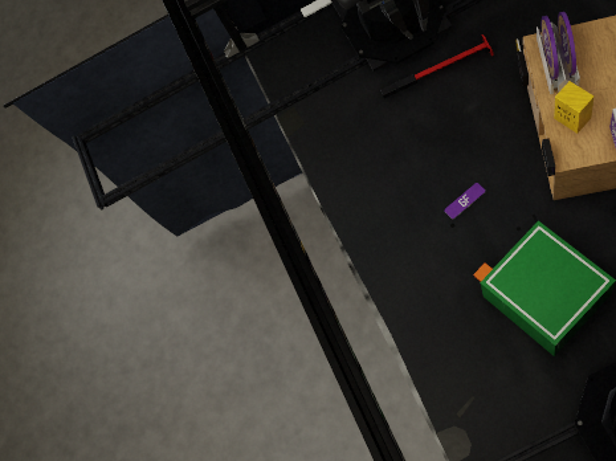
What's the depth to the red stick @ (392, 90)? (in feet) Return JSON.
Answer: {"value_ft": 5.5}
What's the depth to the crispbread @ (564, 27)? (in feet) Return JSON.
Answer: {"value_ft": 4.6}
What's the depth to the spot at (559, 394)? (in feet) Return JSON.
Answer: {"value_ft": 4.6}
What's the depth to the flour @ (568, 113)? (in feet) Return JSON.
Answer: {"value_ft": 4.6}
